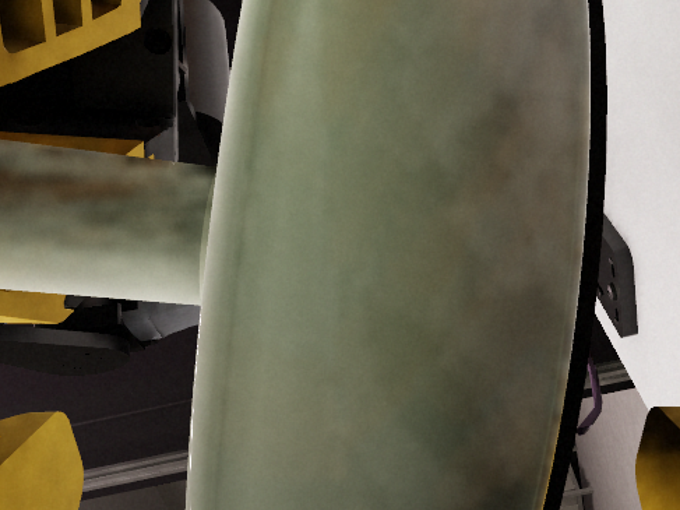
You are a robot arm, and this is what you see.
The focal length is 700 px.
distance camera pixel (254, 496)
Pixel (254, 496) sits 50 mm from the camera.
Which object lies further away from the lens, pixel (164, 14) or pixel (186, 90)?
When pixel (164, 14) and pixel (186, 90) are compared by camera distance, the farther is pixel (186, 90).
How far are pixel (391, 464) and pixel (668, 73) from each other?
The 3D distance between pixel (391, 464) and pixel (668, 73) comes to 308 mm.
